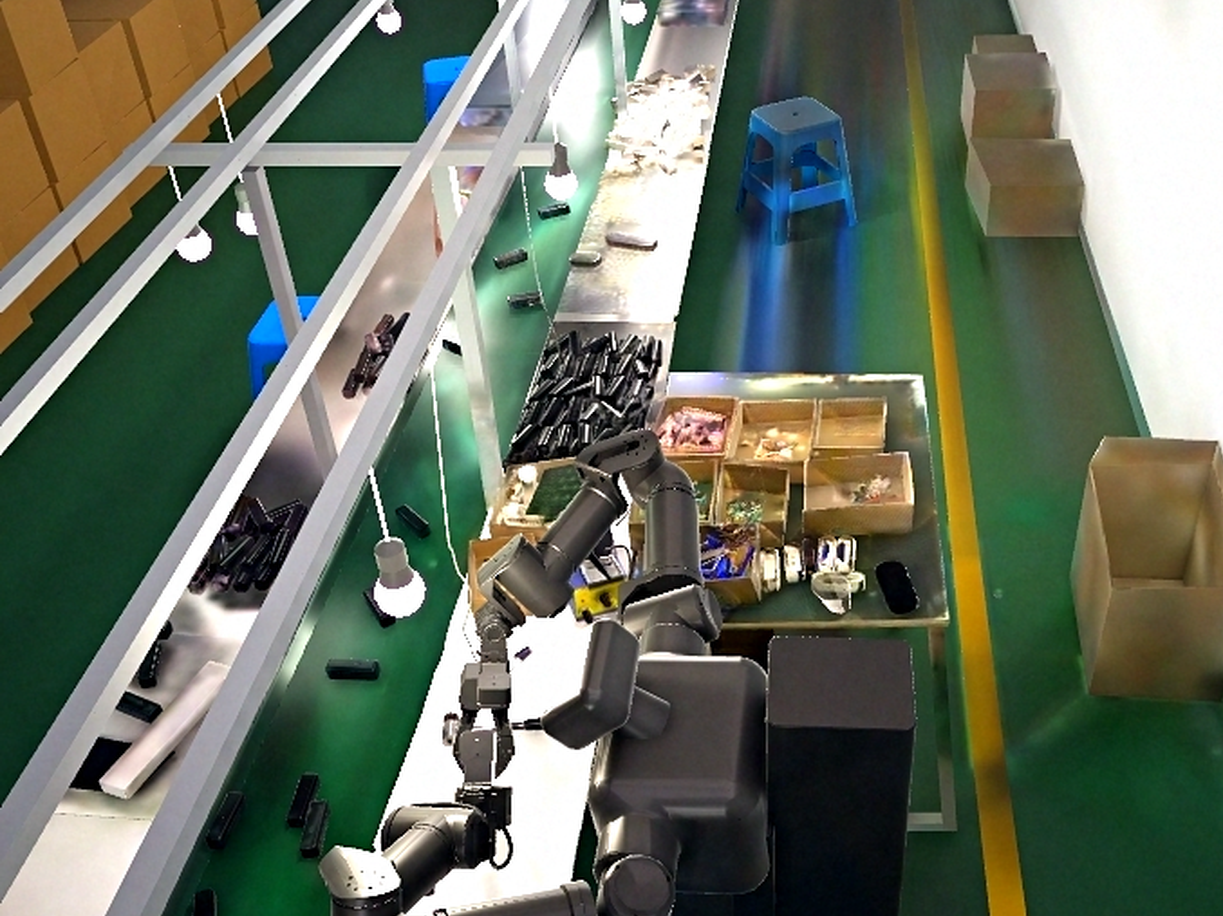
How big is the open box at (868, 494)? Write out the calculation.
True span ≈ 23.0 cm
Edges: (804, 499), (911, 491)
Span in the image = √((911 − 804)² + (499 − 491)²) = 107 px
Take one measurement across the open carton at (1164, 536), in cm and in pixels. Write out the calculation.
True span ≈ 66.1 cm
Edges: (1156, 698), (1170, 439)
Span in the image = √((1170 − 1156)² + (698 − 439)²) = 259 px
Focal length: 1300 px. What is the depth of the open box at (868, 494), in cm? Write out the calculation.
Distance = focal length × true span ÷ span in the image = 1300 × 23.0 ÷ 107 = 279.4 cm
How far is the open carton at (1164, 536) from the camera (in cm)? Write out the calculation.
Distance = focal length × true span ÷ span in the image = 1300 × 66.1 ÷ 259 = 331.8 cm
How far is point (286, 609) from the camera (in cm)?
135.2
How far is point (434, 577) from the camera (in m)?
2.695
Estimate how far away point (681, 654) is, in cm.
178.7
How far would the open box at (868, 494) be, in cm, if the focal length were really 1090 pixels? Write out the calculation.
Distance = focal length × true span ÷ span in the image = 1090 × 23.0 ÷ 107 = 234.3 cm
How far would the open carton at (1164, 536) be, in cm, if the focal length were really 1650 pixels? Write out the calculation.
Distance = focal length × true span ÷ span in the image = 1650 × 66.1 ÷ 259 = 421.1 cm
